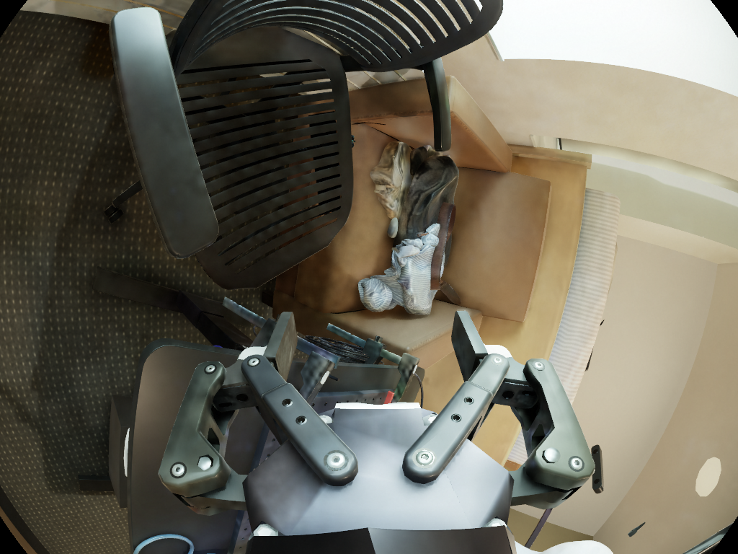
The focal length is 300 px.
What's the z-distance of the black chair at (260, 47) from the camera in inches? Answer: about 18.3 in
Please report the distance between the lens and the spot at (93, 289). (Unit: inches) Answer: about 23.7 in
Looking at this photo, what's the depth of the belt at (446, 224) in inches? Answer: about 34.9 in
What distance separates the spot at (148, 38) from the camera in inches? Answer: about 5.8 in
Tell me how far into the scene the spot at (326, 471) sits, measured from the camera. (Unit: inches) Answer: about 2.8 in
